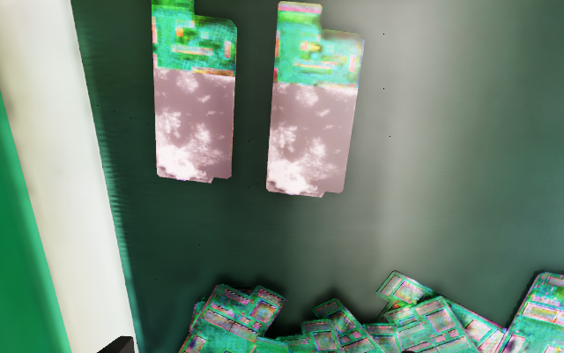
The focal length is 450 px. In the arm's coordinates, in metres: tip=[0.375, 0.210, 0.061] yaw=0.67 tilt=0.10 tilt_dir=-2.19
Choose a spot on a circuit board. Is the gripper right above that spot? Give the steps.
Circuit board: at (331, 59)
Spot straight below the gripper: (303, 162)
Error right in the picture ~ 0.008 m
Error up in the picture ~ 0.051 m
Picture right, in the arm's axes = (cos(yaw), sin(yaw)) = (cos(0.67), sin(0.67)) = (0.784, 0.621)
Picture up, in the arm's axes = (-sin(yaw), cos(yaw)) = (-0.621, 0.784)
Move = error right * picture right + error up * picture up = 0.008 * (0.784, 0.621) + 0.051 * (-0.621, 0.784) = (-0.025, 0.045) m
Goal = tip + move = (0.375, 0.210) + (-0.025, 0.045) = (0.350, 0.255) m
Distance to move = sqrt((-0.025)**2 + 0.045**2) = 0.051 m
Lined up (within 0.02 m)? 0.051 >= 0.02, so no
